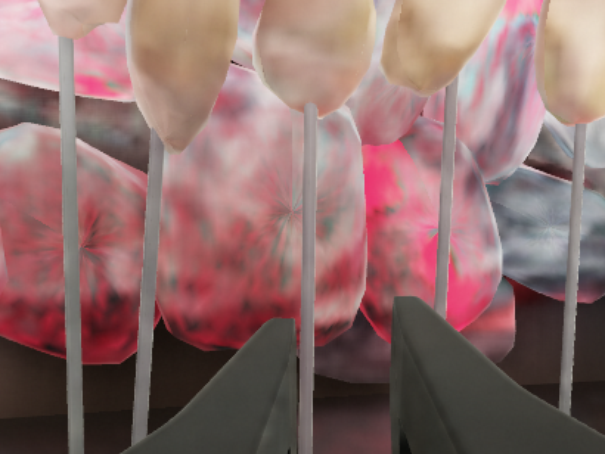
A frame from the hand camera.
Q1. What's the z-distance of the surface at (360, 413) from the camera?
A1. 239 mm

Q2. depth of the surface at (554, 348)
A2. 282 mm

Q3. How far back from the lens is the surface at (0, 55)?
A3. 192 mm

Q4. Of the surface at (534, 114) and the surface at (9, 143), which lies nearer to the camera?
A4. the surface at (9, 143)

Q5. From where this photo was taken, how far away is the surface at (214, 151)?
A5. 195 mm

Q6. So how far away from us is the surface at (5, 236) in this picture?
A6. 195 mm

